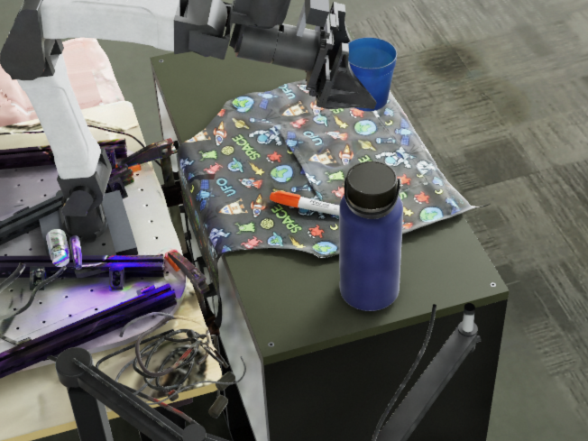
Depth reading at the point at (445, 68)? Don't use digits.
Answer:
three hundred thirty-one centimetres
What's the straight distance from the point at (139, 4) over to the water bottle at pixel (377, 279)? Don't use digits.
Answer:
fifty-two centimetres
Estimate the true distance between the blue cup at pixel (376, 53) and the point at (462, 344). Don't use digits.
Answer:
forty-five centimetres
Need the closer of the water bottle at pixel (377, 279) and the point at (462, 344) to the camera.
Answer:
the point at (462, 344)
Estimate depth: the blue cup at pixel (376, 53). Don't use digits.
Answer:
one hundred fifty-eight centimetres
